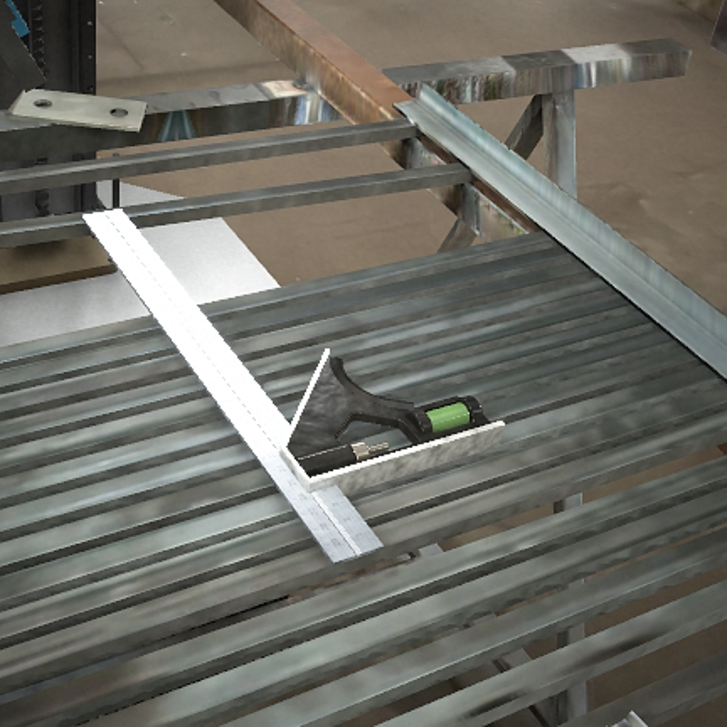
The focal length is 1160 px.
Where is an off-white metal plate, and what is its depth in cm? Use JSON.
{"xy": [101, 116], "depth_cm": 90.2}
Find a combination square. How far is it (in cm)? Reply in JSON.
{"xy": [443, 428], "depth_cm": 56.6}
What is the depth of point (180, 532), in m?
0.502
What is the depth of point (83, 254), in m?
1.492
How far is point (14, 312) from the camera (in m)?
1.404
